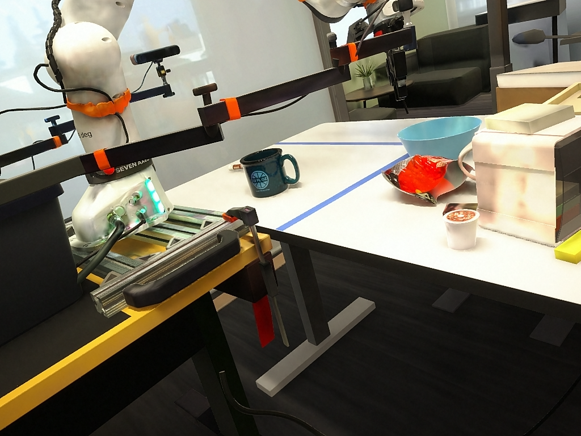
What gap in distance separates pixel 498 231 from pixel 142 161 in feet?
2.170

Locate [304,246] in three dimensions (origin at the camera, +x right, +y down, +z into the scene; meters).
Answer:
(0.026, 0.052, 0.785)

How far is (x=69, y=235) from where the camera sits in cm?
103.3

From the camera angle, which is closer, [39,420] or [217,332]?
[39,420]

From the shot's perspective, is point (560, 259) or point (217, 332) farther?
point (217, 332)

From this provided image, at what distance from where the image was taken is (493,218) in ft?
2.030

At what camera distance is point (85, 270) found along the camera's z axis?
2.428ft

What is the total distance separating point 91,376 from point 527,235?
0.804 m

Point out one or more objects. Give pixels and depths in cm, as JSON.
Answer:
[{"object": "wooden shape sorter box", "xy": [557, 98], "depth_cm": 66.6}, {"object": "red snack bag", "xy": [438, 175], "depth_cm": 72.8}, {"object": "dark green mug", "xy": [269, 165], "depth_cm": 99.5}, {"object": "small white container", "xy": [457, 233], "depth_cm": 58.9}]

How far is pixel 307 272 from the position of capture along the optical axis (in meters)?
1.546

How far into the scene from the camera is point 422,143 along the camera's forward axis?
0.908 meters

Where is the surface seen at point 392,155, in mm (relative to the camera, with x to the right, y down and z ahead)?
(255, -154, 1085)

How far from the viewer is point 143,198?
0.880 metres

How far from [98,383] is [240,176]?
650mm

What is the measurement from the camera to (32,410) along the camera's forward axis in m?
0.778

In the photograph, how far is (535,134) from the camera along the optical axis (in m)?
0.541

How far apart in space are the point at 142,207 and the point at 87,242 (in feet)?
0.415

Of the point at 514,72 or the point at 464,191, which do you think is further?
the point at 514,72
